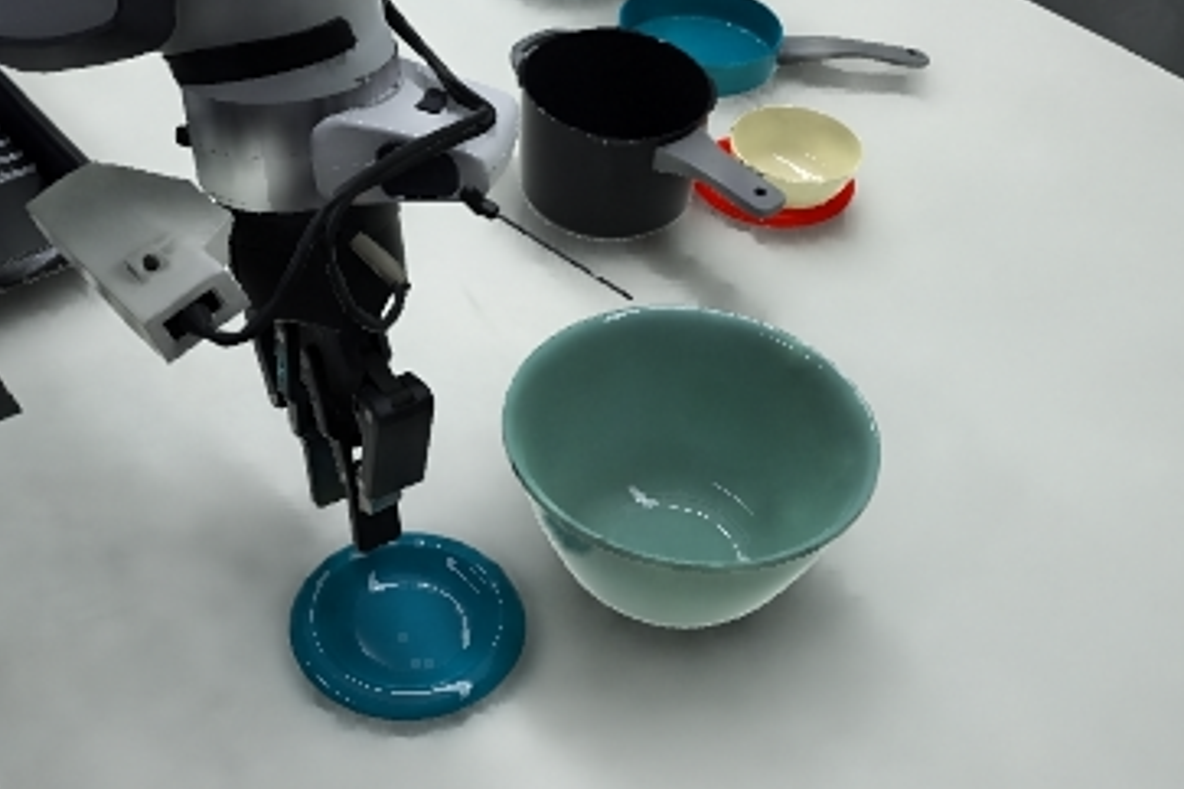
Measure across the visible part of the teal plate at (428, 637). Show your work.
True size ≈ 10.4 cm
Edges: (291, 625), (525, 625)
Apparent size = 525 - 291 = 234 px
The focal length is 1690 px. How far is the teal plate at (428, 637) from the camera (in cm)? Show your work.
Distance from the camera = focal length · true size / apparent size = 1690 · 10.4 / 234 = 75.1 cm
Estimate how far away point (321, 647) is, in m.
0.738
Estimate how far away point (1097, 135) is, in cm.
112.8
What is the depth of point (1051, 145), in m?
1.115
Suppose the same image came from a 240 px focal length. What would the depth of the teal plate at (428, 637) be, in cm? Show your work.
Distance from the camera = focal length · true size / apparent size = 240 · 10.4 / 234 = 10.7 cm
